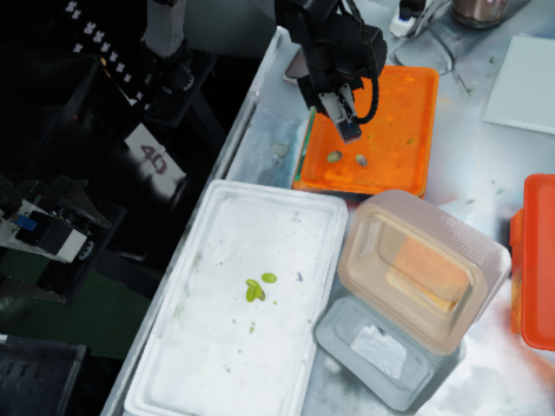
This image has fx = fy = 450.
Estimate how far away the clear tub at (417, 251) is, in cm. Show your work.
Actual size ≈ 20.3 cm
Edges: (346, 237), (471, 321)
Size in the image = √((471 − 346)² + (321 − 237)²) = 151 px
Depth = focal length × actual size / size in the image = 450 × 20.3 / 151 = 60.5 cm
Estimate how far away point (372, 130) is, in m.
0.890
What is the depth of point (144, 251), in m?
1.600
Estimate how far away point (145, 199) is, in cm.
154.8
